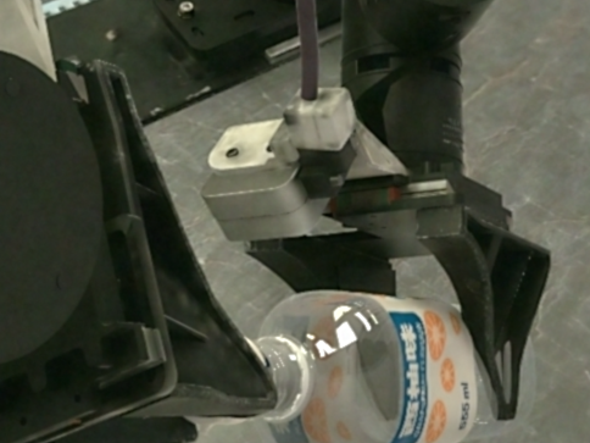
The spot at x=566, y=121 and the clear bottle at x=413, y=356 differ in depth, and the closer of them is the clear bottle at x=413, y=356.
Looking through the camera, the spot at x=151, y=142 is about 748 mm away.
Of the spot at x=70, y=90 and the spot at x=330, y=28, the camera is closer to the spot at x=70, y=90.
